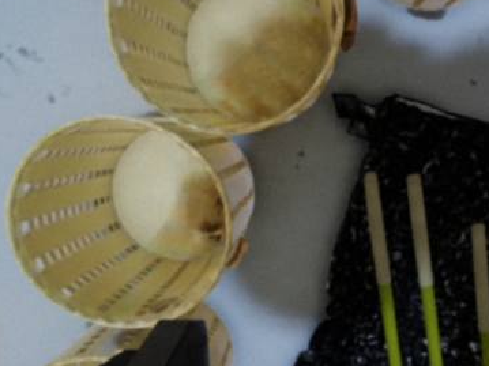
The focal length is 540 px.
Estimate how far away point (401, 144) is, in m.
0.29
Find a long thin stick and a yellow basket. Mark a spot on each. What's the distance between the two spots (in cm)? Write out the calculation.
Long thin stick: at (481, 245), depth ≈ 30.0 cm
Yellow basket: at (267, 78), depth ≈ 28.7 cm
Difference across the image ≈ 14.7 cm
Depth difference = 30.0 − 28.7 = 1.3 cm
Total distance = √(difference across the image² + depth difference²) = √(14.7² + 1.3²) = 14.8 cm
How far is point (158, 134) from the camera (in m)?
0.29
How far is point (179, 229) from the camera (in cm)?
30.3
